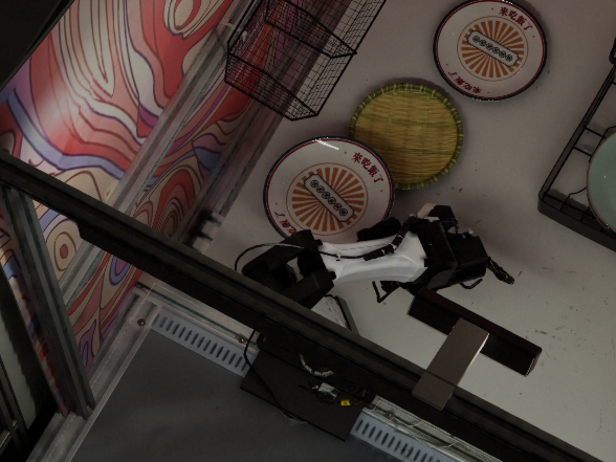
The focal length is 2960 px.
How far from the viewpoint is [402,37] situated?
4.678 metres

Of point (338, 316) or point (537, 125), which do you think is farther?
point (537, 125)

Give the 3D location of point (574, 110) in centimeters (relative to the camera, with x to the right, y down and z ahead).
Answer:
(41.7, -18.8, 462.8)

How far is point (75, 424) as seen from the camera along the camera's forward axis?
4465 millimetres

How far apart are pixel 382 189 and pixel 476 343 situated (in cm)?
100.5

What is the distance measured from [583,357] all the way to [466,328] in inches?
39.16

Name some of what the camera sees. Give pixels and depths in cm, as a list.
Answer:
- yellow patterned plate (402,116): 462.1 cm
- white plate (481,38): 466.7 cm
- black dish rack (556,213): 450.2 cm

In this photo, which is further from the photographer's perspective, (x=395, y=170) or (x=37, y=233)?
(x=395, y=170)

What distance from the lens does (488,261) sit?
169.97 inches

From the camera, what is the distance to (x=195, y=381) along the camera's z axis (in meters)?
4.487

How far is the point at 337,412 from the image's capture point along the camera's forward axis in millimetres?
4451

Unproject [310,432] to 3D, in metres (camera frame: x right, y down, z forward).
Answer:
(0.004, 0.303, 4.455)

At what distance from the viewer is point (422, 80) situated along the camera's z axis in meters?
4.651

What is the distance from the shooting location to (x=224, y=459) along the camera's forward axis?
14.574 feet

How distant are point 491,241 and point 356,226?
0.740ft

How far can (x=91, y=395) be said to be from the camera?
443.3 cm

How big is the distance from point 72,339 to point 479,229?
0.721 m

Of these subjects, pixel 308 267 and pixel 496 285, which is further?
pixel 496 285
